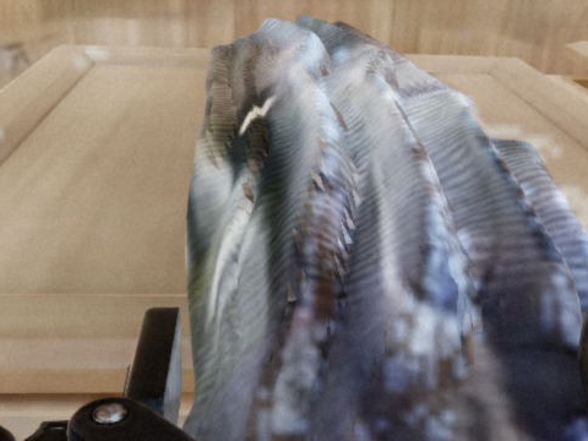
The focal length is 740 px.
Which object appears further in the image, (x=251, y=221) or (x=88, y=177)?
(x=88, y=177)

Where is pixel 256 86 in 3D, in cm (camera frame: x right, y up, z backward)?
(-1.9, 6.8, -37.2)

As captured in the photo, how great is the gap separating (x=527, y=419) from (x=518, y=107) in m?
0.521

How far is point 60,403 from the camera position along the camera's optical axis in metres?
0.271

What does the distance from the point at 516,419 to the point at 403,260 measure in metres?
0.044

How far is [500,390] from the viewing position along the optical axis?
15.8 cm

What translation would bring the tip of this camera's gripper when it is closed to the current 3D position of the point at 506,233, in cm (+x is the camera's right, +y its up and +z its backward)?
(3.8, 2.0, -2.6)

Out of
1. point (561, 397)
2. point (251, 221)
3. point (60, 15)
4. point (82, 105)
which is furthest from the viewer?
point (60, 15)

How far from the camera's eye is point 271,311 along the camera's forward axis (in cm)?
17.5

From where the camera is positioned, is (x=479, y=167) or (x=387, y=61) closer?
(x=479, y=167)

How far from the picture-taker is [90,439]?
0.337ft

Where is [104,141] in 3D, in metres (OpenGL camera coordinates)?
(-0.131, 0.055, -0.512)

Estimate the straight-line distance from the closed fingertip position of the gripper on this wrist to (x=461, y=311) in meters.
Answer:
0.021

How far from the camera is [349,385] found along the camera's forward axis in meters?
0.157

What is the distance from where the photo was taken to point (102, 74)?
2.280ft

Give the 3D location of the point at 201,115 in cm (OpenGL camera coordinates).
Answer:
(-7.3, 8.2, -57.8)

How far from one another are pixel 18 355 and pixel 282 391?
0.486 feet

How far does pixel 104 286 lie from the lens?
327 millimetres

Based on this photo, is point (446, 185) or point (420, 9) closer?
point (446, 185)

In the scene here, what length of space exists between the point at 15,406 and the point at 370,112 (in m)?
0.169

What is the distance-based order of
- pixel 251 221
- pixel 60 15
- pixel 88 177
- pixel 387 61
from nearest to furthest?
1. pixel 251 221
2. pixel 387 61
3. pixel 88 177
4. pixel 60 15

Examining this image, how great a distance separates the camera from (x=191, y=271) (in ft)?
0.771

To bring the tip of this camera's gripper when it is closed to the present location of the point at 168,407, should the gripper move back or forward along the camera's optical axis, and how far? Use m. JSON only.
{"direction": "back", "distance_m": 0.044}

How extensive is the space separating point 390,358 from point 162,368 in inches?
2.12

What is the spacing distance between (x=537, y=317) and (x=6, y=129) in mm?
430

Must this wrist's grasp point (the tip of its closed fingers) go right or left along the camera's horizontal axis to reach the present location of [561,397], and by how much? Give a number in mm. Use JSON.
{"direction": "right", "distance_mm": 38}

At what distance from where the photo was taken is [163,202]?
1.364ft
